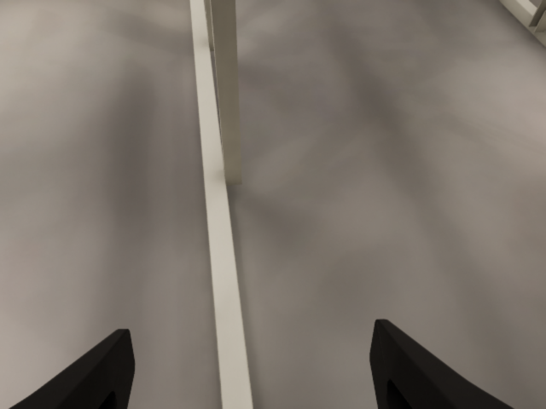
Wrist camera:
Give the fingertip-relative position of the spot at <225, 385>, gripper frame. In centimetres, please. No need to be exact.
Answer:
left: 1 cm, then down: 5 cm, then forward: 3 cm
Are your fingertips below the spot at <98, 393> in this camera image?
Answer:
no
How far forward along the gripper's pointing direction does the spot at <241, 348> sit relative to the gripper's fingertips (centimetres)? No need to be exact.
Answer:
4 cm
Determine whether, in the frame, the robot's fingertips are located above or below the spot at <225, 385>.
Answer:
above
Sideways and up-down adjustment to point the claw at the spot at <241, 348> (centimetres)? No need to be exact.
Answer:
left: 1 cm, then down: 5 cm
